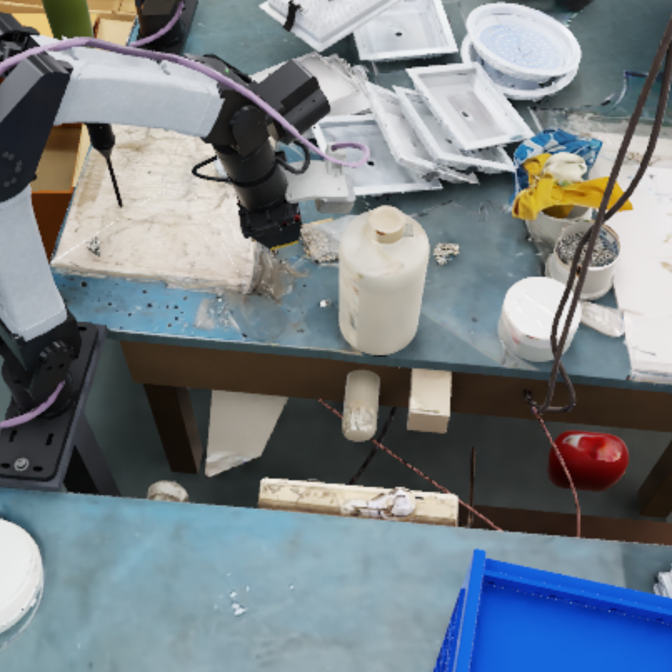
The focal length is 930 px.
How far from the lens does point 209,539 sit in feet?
3.26

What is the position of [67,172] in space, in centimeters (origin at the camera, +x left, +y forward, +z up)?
(53.6, 189.2, 32.7)

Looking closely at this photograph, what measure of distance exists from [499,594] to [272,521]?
1.310 feet

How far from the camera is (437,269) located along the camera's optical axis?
1.18 metres

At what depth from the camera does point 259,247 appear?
119.9 cm

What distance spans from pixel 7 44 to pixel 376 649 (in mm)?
645

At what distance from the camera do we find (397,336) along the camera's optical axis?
3.537 ft

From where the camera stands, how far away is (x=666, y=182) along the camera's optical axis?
49.64 inches

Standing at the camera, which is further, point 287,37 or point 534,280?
point 287,37

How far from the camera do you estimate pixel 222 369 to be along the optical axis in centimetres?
120.7

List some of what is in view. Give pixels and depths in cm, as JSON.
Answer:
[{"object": "white square light housing", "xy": [332, 17], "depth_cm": 126.6}]

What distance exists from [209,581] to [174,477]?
0.59 meters

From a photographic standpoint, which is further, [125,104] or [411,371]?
[411,371]

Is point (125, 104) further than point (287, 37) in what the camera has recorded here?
No

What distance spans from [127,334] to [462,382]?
0.42 meters

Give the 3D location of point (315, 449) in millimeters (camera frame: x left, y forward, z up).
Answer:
(33, 1569, -190)

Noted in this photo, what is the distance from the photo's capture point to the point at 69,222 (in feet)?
3.96

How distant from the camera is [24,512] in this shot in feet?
3.31
